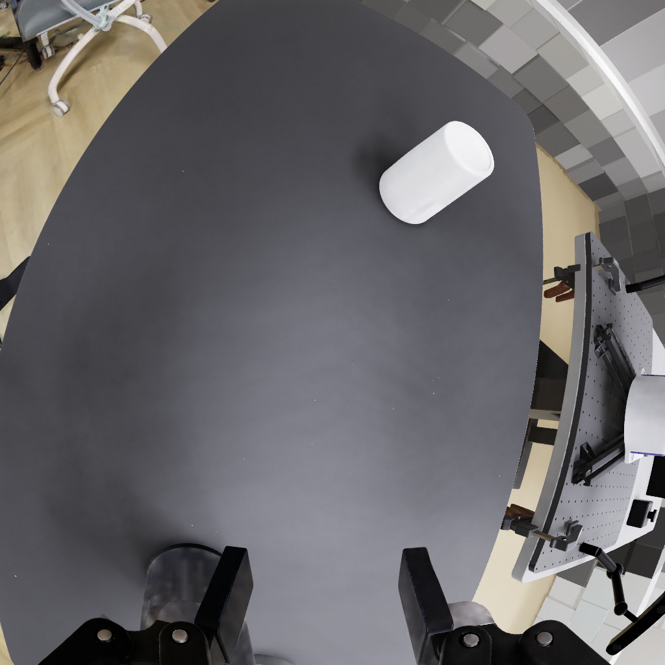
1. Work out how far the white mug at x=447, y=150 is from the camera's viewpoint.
approximately 27.8 cm
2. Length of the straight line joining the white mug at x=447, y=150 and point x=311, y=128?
approximately 17.9 cm
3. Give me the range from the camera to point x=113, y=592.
approximately 22.6 cm
